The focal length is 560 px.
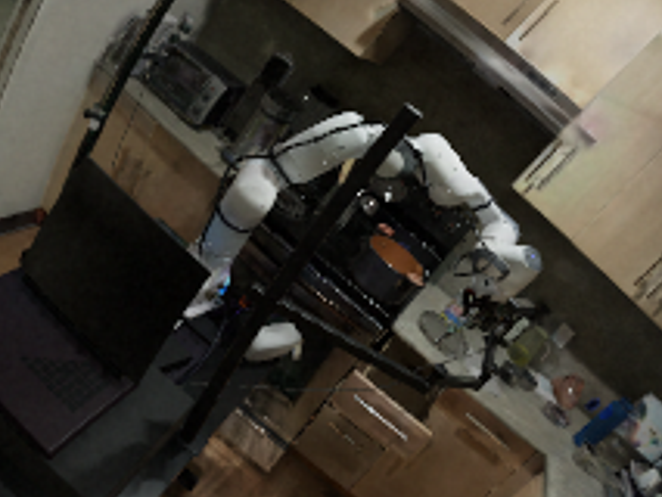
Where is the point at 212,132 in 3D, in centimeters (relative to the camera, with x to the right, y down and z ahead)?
(-50.7, -48.7, 230.6)

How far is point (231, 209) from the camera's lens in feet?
4.258

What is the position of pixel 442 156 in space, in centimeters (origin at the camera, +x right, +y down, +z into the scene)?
(25.2, -21.7, 128.5)

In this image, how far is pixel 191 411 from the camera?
3.614ft

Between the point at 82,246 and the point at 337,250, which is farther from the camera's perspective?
the point at 337,250

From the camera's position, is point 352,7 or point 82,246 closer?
point 82,246

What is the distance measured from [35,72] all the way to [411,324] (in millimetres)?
1766

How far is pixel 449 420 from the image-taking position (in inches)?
76.27

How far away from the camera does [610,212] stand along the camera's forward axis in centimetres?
183.8

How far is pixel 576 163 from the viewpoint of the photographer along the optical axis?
1.859 m

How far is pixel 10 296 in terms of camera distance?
1.007m

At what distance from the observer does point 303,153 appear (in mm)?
1294

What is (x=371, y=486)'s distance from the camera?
6.969 feet

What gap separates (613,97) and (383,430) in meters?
1.383

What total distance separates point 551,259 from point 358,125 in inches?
53.12

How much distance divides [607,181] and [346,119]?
1.090 meters

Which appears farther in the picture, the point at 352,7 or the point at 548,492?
the point at 352,7
